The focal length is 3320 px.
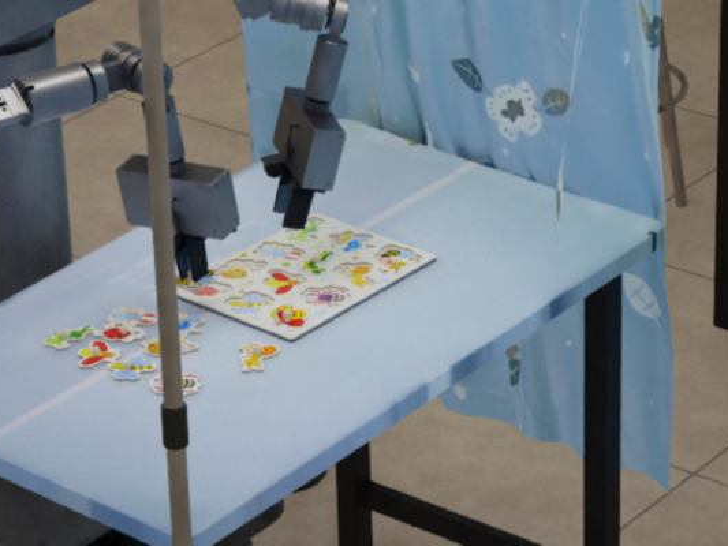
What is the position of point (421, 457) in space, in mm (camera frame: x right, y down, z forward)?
(95, 307, 5498)

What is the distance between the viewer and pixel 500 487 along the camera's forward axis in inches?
212.81

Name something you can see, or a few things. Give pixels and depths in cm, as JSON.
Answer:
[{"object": "white puzzle board", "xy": [370, 257], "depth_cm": 449.4}]

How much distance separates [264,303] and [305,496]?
1.061m

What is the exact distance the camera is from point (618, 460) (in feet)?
15.548

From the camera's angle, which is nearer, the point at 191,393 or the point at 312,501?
the point at 191,393

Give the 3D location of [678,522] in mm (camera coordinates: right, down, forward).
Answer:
(501, 398, 5296)

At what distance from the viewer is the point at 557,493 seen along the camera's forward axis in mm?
5385

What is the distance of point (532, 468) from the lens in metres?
5.457

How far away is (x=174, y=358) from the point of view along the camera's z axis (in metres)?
3.556

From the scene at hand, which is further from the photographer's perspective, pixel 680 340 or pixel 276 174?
pixel 680 340

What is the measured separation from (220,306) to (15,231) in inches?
13.95

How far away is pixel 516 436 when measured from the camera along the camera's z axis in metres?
5.554

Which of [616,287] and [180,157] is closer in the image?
[180,157]

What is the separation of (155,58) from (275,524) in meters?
2.026

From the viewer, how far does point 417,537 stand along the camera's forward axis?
17.314 feet

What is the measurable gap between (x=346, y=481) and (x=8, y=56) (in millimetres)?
983

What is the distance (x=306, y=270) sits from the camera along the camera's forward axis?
446.3cm
